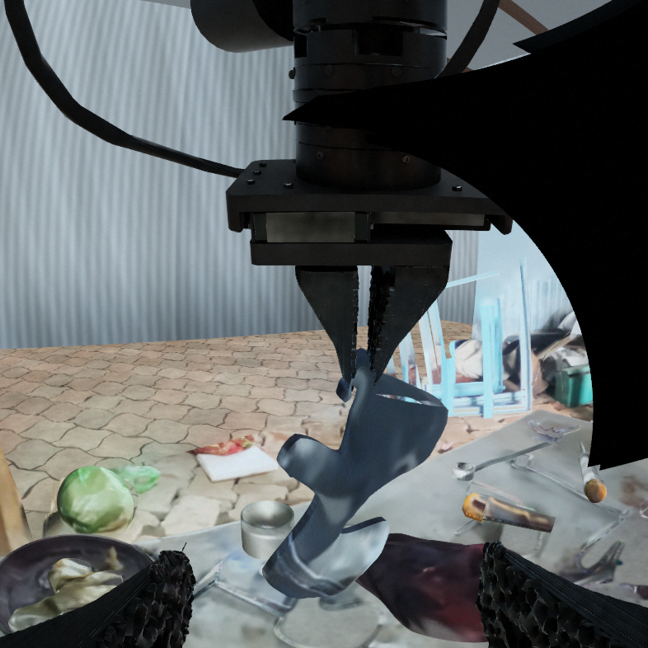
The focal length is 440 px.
Prompt: How far must the arm move sideways so the gripper is aligned with the orange tipped screwdriver at [479, 510]? Use a full sentence.
Response: Relative to the jaws, the side-to-side position of the orange tipped screwdriver at [479, 510] is 16.3 centimeters right.

Prompt: Where along the depth axis is the spot at pixel [467, 500], counting from the camera? Use a full sentence.
Response: The spot at pixel [467, 500] appears at a camera distance of 39.8 centimeters.

Prompt: Does the extended centerline of the gripper come within 4.8 centimeters of the spot at pixel [365, 565]?
Response: No

Prompt: To point the jaws dead-on at the spot at pixel [352, 78], how much should they move horizontally and vertically in the gripper's own frame? Use a full sentence.
Response: To aim the arm at the spot at pixel [352, 78], jog it 0.7 centimeters right and 12.8 centimeters up.

Prompt: How much left-right adjustment before the fingers are lined up with the spot at pixel [467, 500]? Use a full sentence.
Response: Measured sideways from the fingers, the position of the spot at pixel [467, 500] is 15.3 centimeters right.

Prompt: Along the approach direction, how far must the gripper still advance to reach the orange tipped screwdriver at [479, 510]? Use a full sentence.
Response: Looking down the gripper's axis, the fingertips are behind the orange tipped screwdriver at [479, 510] by 26.5 centimeters.

